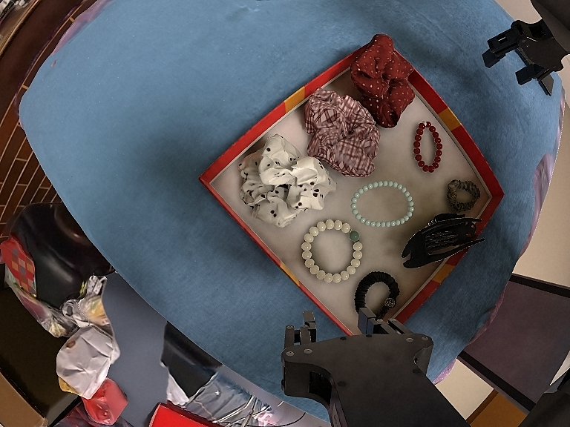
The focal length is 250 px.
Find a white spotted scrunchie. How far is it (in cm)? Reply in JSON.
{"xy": [270, 171], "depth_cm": 19.9}
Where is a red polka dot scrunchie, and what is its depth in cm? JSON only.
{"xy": [380, 62], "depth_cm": 20.4}
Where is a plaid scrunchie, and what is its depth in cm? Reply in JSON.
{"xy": [355, 150], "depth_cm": 22.8}
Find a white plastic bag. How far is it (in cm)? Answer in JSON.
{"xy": [86, 366], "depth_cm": 41.7}
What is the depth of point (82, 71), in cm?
25.4
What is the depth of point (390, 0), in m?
0.272
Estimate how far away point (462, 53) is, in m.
0.274
